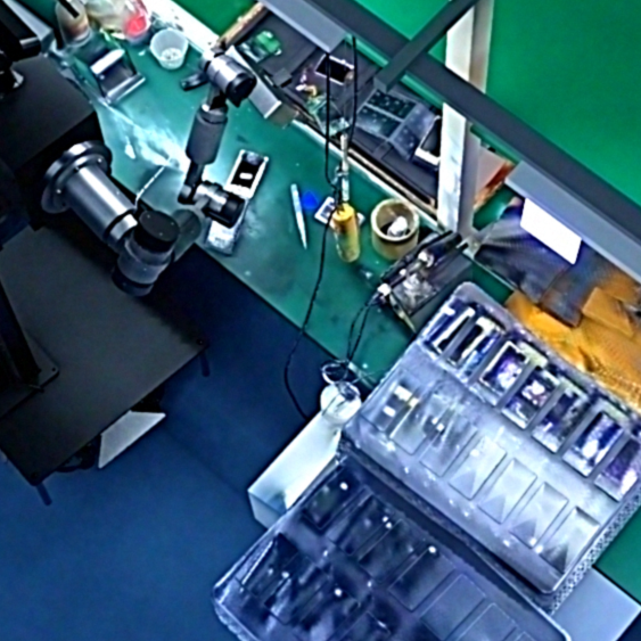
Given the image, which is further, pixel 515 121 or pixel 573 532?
pixel 573 532

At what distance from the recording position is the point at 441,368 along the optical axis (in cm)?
318.0

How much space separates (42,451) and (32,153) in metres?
0.994

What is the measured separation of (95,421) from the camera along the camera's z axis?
3.799 meters

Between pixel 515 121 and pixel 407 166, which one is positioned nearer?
pixel 515 121

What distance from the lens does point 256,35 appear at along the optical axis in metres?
3.622

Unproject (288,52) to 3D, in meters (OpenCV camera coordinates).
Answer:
(-0.065, -0.548, 3.609)

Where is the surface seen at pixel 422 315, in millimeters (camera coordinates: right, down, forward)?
(195, -9, 3372)

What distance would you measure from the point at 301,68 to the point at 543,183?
112.8cm

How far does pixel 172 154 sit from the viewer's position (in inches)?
140.77

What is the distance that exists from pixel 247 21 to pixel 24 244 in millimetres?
740

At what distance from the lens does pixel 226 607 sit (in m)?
3.090

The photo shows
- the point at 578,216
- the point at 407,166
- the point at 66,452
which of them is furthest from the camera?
the point at 66,452

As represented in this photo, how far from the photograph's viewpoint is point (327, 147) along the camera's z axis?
297.2cm

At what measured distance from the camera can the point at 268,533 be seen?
314.2 cm

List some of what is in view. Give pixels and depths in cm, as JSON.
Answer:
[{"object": "tan tube cup", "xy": [407, 210], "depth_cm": 345.1}, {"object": "metal fixture", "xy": [107, 73], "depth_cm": 366.0}]

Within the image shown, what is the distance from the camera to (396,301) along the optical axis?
10.976 ft

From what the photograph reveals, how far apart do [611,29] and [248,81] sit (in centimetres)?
65.4
